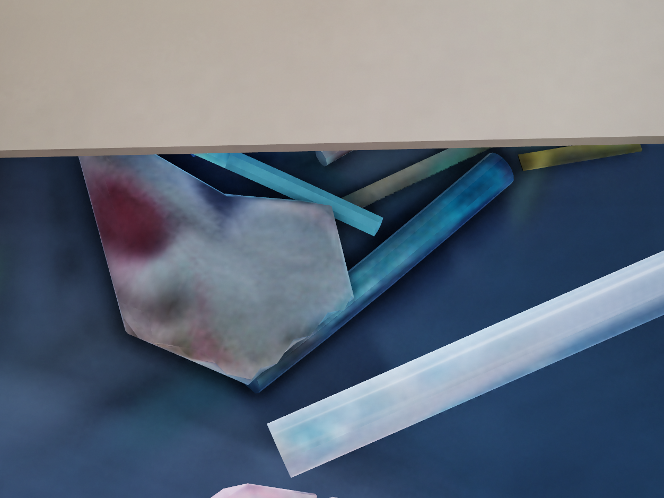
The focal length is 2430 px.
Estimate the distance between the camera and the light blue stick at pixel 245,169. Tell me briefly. Roughly 0.566 meters.
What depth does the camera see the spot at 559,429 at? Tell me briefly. Roughly 0.551 meters from the viewpoint.
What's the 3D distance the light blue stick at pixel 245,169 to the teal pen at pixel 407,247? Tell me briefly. About 0.042 meters, straight-line.
